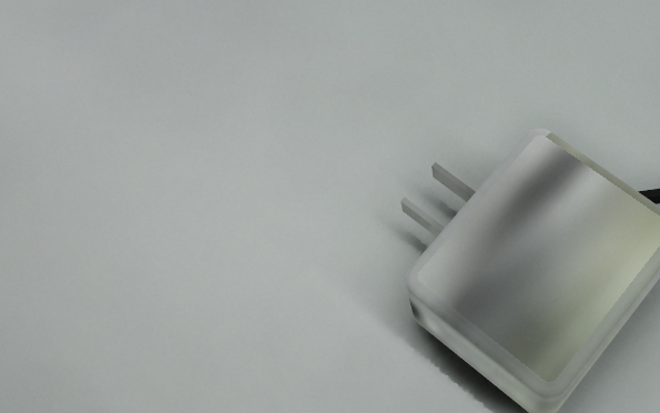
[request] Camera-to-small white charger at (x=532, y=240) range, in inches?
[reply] 9.1 in
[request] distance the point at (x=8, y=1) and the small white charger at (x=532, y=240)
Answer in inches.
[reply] 7.3 in
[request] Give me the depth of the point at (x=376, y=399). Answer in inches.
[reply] 10.0 in
